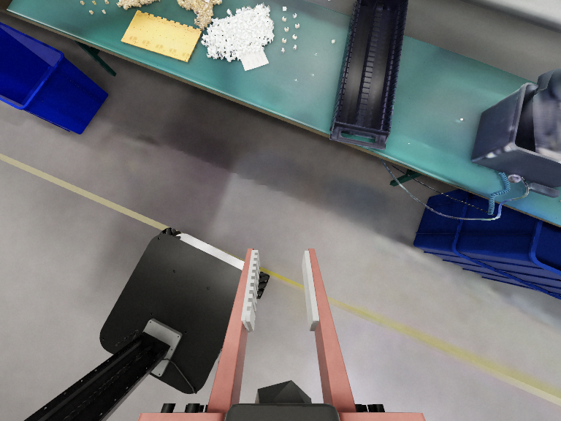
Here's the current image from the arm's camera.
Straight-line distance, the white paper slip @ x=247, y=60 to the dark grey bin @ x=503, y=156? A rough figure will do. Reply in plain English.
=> I get 68 centimetres.
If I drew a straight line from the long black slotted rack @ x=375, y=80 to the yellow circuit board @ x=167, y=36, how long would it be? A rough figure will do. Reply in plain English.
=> Roughly 60 centimetres.
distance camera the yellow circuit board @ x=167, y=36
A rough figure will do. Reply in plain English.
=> Its depth is about 48 centimetres.
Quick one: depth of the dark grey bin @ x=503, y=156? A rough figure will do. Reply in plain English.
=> Roughly 39 centimetres.
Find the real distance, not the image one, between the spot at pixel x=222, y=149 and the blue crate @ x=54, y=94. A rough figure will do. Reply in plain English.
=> Roughly 104 centimetres.
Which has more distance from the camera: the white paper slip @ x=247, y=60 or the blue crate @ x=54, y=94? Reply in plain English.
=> Farther: the blue crate
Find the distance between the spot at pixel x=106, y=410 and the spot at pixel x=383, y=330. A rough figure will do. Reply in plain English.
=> About 133 centimetres, straight-line.
